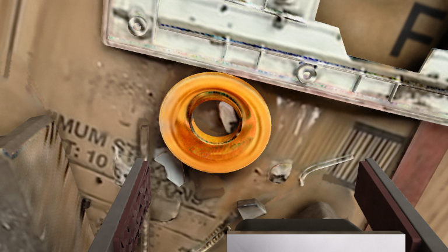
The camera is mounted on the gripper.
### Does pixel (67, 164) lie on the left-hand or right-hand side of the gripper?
Left.

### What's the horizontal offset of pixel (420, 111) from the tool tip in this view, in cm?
Right: 9.9 cm.

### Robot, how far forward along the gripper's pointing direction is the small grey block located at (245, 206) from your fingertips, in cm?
6.4 cm.

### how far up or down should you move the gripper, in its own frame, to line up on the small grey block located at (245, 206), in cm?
Down: 6.0 cm.

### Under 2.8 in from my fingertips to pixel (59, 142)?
No.

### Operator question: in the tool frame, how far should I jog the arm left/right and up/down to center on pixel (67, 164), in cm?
Left: 11.9 cm, down: 3.4 cm.

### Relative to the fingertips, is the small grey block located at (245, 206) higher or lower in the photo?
Lower.

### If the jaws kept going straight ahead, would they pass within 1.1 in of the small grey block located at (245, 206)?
No.

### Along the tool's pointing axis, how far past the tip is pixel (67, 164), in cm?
7.4 cm.

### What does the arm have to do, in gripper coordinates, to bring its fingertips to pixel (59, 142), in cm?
Left: 12.2 cm, down: 1.7 cm, forward: 7.5 cm.

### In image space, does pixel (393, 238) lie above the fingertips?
No.

